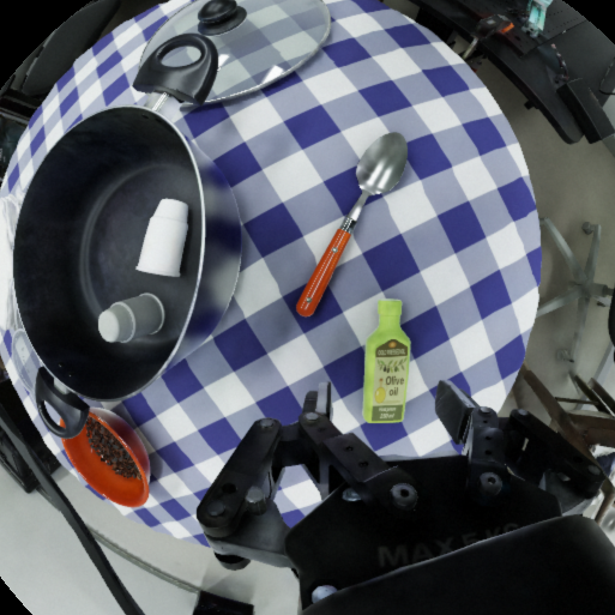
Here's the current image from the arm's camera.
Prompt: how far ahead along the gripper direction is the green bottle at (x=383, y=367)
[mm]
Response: Roughly 86 millimeters

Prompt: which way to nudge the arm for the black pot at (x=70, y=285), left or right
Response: Left

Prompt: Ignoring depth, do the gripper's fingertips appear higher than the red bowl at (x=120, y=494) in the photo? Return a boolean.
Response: True

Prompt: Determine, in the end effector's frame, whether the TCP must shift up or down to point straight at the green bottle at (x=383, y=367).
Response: Down

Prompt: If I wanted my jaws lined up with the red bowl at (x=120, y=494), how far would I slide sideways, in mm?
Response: Left 337 millimeters

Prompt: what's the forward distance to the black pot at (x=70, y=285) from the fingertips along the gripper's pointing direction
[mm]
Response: Roughly 84 millimeters

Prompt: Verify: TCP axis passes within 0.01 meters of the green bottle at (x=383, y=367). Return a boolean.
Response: False

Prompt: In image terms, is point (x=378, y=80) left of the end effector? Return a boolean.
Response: False

